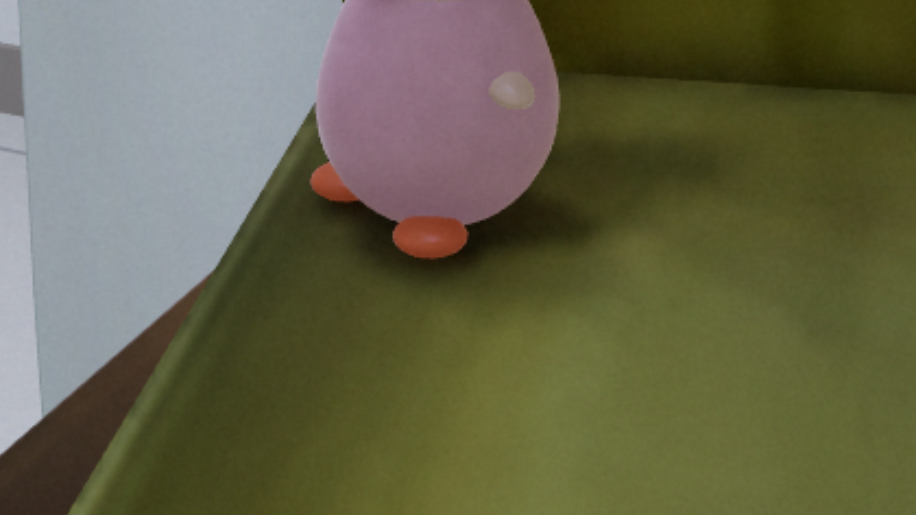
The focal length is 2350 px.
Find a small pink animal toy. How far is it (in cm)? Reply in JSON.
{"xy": [395, 118], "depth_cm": 25.8}
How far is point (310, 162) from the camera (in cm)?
29.0
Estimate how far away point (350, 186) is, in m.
0.268
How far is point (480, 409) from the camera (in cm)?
23.3
